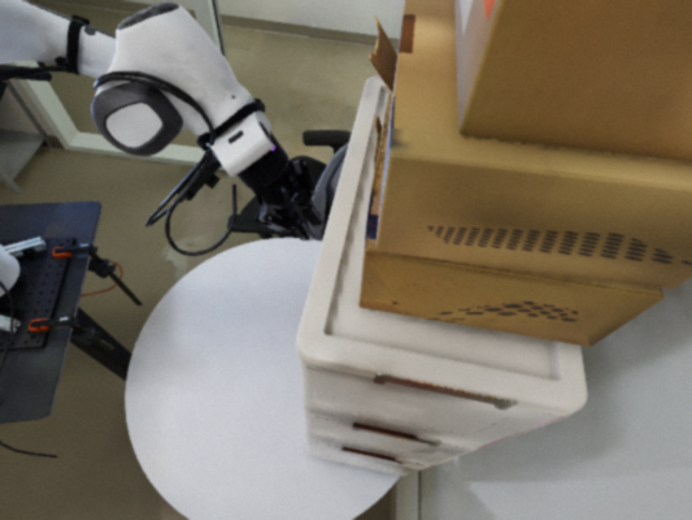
Which is closer to the camera if you compare the point at [57, 215] and the cabinet tier seen at [461, 424]? Reply in plain English. Answer: The cabinet tier seen at [461, 424], by the look of it.
Find the depth of the point at [597, 133]. Reply in plain English. Answer: 240 mm or so.
In terms of distance to the camera, which is greater: the point at [487, 316] or the brown cardboard box seen at [609, 232]? Reply in plain English. Answer: The point at [487, 316] is deeper.
What's the distance from my viewpoint to the point at [117, 382]? Reply in plain English. Answer: That's 1820 mm.
Camera-to-point at [653, 40] range? Reply in plain English. Answer: Close to 195 mm.
Report the depth value at the point at [412, 290]. Reply in plain English. Answer: 376 mm.
